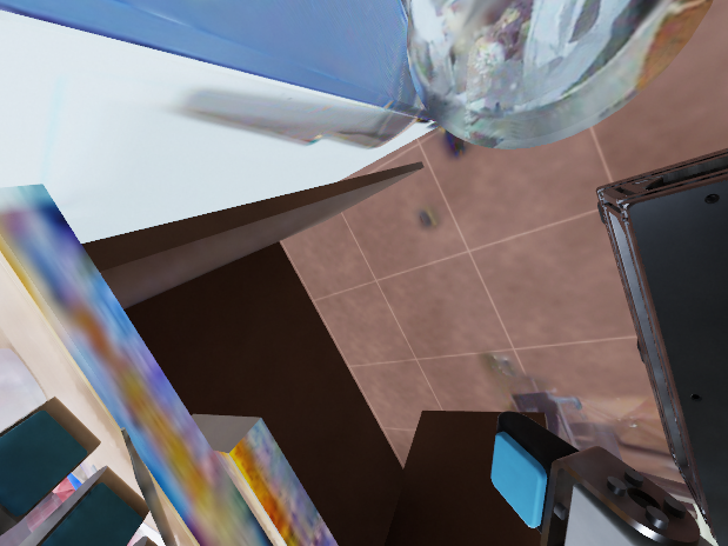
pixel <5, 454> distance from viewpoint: 3 inches
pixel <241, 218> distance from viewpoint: 9 inches
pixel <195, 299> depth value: 21 inches
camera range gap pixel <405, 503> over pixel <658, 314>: 20 inches
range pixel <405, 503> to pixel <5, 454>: 39 inches
